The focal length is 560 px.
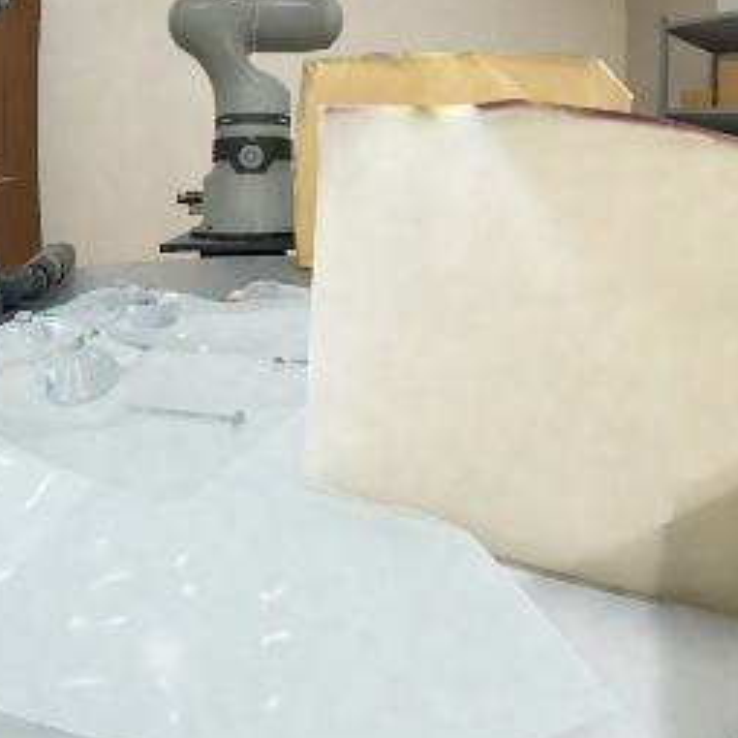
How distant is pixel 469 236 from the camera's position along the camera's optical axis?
0.107 m

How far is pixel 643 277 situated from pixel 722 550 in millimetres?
58

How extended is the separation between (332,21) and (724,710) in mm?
856

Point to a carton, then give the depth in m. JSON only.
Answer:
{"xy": [623, 405], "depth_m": 0.102}

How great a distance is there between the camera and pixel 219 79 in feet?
2.338

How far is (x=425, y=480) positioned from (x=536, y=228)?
58mm

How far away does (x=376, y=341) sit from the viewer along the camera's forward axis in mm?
119

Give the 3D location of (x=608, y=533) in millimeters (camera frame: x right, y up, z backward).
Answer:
(51, -33, -107)

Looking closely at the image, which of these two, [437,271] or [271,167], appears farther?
[271,167]

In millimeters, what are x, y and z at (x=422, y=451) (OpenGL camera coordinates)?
(12, -18, -119)

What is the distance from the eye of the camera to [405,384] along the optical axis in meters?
0.118

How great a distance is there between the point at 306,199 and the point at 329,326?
1.370 ft

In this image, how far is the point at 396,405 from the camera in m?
0.120

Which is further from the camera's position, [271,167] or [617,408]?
[271,167]

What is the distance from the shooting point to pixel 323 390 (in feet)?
0.412

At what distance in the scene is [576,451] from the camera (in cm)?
10.7

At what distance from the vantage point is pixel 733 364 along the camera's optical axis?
92 millimetres
